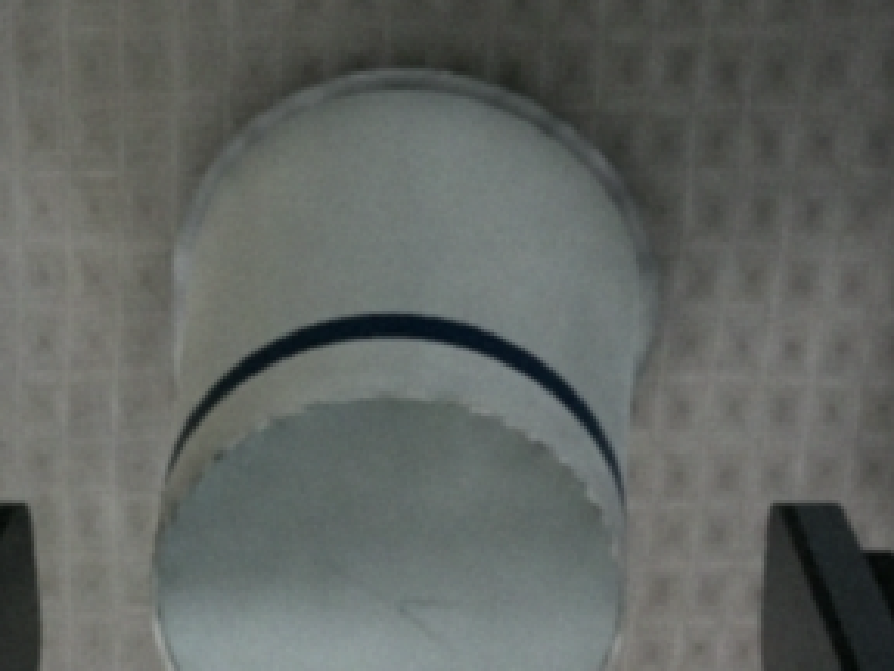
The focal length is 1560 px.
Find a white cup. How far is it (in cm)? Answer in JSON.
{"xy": [414, 470], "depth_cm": 16.1}
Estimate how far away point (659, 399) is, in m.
0.250
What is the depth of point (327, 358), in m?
0.164
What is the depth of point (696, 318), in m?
0.245
